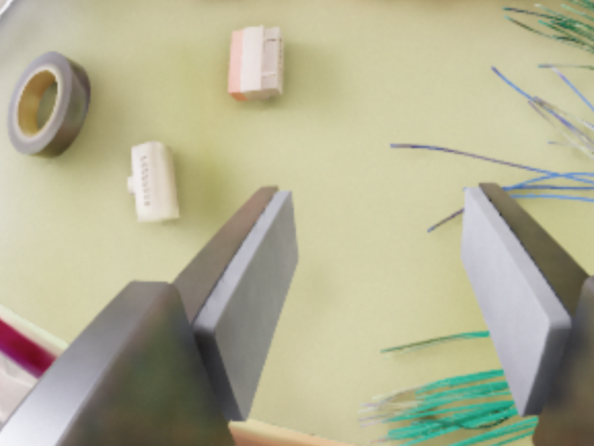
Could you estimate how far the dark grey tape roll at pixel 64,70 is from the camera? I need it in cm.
18.2 centimetres.
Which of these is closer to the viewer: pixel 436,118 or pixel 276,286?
Pixel 276,286.
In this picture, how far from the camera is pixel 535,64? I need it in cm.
14.8 centimetres.
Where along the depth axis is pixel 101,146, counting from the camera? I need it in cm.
19.4 centimetres.
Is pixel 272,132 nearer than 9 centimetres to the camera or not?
No.
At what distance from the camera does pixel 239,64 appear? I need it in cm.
16.4 centimetres.
